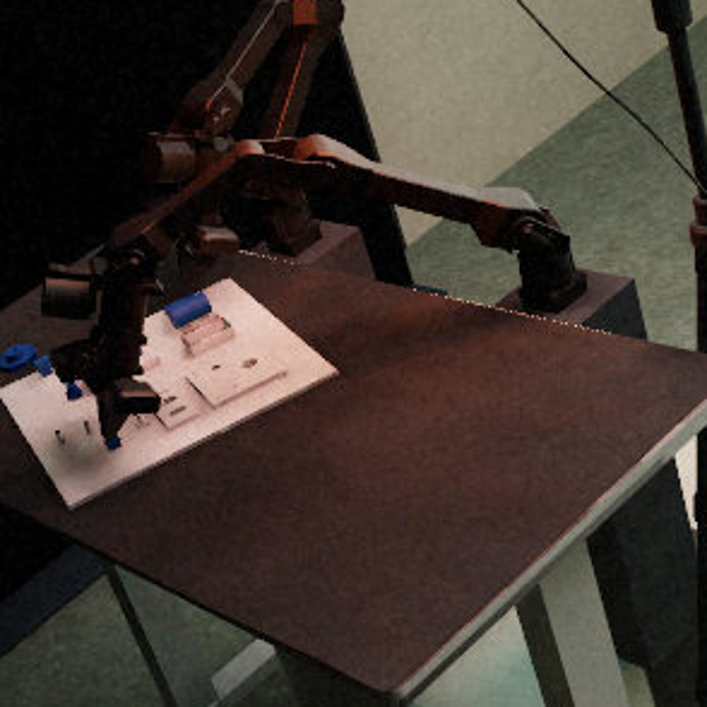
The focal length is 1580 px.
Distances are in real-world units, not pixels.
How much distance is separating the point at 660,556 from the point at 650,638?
0.118 metres

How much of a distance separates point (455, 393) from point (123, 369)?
0.409 m

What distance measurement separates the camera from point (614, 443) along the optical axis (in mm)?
1744

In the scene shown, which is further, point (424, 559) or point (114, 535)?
point (114, 535)

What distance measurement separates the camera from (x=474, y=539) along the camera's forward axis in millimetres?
1667

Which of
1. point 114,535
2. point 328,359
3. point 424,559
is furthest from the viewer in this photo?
point 328,359

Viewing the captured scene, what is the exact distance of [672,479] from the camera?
2.176 meters

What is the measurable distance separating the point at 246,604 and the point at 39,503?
0.411m

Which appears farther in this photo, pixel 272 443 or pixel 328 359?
pixel 328 359

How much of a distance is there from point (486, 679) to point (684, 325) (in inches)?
55.91

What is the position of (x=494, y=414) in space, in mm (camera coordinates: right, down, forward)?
(162, 71, 1855)

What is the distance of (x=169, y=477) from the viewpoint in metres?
1.934

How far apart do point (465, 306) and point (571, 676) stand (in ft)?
1.725

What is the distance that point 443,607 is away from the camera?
1.588 metres

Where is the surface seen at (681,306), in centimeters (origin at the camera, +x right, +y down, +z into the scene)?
(72.3, -10.4, 358.9)

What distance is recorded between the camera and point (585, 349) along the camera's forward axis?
1919 millimetres

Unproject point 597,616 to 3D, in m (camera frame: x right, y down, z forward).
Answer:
(0.271, 0.294, 1.800)

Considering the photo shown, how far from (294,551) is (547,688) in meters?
0.340

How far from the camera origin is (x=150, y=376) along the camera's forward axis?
7.069ft

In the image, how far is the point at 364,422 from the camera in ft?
6.294

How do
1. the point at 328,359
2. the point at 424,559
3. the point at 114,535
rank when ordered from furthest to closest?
the point at 328,359 → the point at 114,535 → the point at 424,559

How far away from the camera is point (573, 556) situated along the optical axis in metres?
1.747
